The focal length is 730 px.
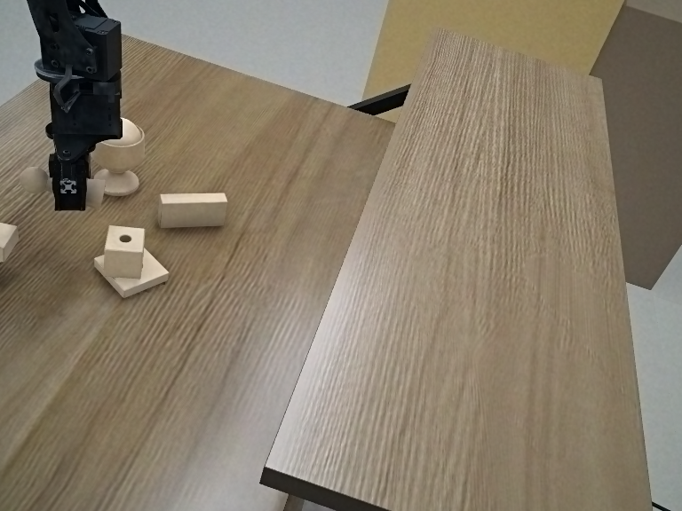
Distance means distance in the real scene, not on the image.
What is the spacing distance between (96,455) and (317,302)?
231 millimetres

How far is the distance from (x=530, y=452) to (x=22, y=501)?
30.6 cm

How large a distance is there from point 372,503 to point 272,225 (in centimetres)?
39.9

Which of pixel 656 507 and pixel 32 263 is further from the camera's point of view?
pixel 656 507

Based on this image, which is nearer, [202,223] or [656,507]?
[202,223]

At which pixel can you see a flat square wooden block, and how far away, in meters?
[151,268], 0.618 meters

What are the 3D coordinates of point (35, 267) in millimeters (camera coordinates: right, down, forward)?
(-251, 10, 602)

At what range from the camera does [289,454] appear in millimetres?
362

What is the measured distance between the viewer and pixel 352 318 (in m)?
0.446

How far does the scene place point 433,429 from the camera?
394mm

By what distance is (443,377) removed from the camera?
425mm

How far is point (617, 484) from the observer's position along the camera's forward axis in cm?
39.4

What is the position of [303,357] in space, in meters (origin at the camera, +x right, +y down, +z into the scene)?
(-0.030, 0.083, 0.593)

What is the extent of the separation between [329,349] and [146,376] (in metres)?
0.187

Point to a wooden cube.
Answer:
(120, 240)

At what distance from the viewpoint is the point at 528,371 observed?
0.445m

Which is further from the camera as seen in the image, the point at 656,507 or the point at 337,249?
the point at 656,507

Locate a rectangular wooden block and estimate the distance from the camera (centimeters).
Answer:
(216, 208), 68.0 centimeters

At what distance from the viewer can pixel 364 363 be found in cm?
42.0

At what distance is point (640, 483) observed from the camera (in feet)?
1.308
